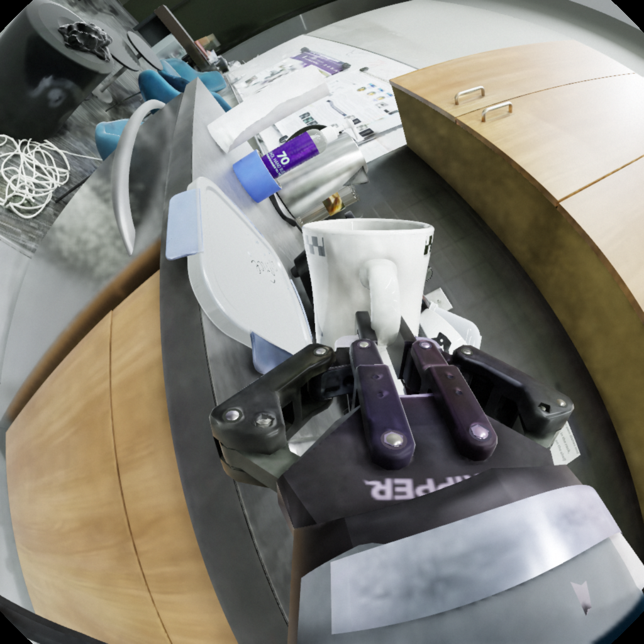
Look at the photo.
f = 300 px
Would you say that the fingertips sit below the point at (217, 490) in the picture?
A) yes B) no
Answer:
B)
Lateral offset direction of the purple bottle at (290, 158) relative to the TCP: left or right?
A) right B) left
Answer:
B)
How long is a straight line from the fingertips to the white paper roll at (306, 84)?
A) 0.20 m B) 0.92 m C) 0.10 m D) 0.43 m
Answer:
D)
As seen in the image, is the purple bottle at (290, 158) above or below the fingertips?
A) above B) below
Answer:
A)
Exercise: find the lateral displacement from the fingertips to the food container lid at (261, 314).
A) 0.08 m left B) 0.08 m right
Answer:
A)
